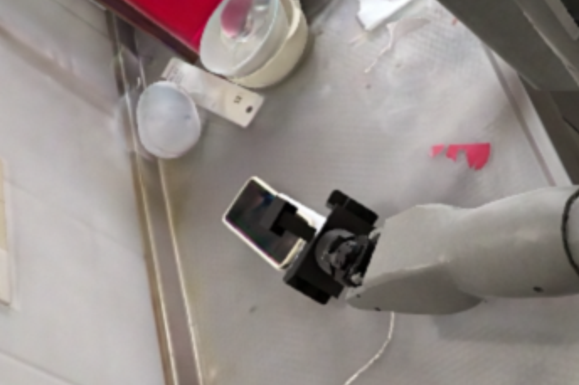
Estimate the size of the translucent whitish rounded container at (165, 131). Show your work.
Real size ≈ 12.7 cm
Edge pixels: (168, 81), (168, 158)
Apparent size = 158 − 81 = 77 px
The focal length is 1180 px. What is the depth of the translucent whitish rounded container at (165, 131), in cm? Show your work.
Distance = focal length × real size / apparent size = 1180 × 12.7 / 77 = 194.6 cm
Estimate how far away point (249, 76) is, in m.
1.776
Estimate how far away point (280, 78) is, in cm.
179.6
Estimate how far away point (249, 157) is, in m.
1.791
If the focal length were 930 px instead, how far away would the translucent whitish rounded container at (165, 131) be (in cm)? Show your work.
Distance = focal length × real size / apparent size = 930 × 12.7 / 77 = 153.4 cm
